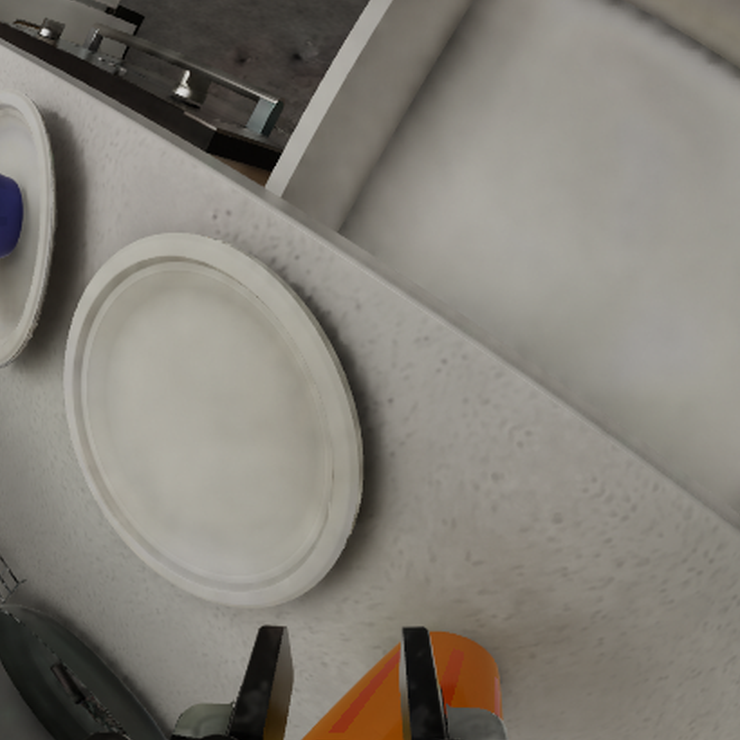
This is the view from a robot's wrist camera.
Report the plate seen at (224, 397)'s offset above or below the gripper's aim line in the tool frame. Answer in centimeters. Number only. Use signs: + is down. -3.9
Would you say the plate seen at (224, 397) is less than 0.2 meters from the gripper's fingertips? Yes.
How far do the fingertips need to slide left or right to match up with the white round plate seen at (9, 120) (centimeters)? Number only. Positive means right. -21.9
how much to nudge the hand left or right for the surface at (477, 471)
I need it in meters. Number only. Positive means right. 0.046
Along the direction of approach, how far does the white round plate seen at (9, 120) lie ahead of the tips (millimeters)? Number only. 151
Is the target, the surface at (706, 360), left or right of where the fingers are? right
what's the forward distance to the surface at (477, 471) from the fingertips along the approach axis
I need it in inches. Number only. 2.7
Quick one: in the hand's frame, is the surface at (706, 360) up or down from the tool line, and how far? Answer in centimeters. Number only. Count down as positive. -4.2
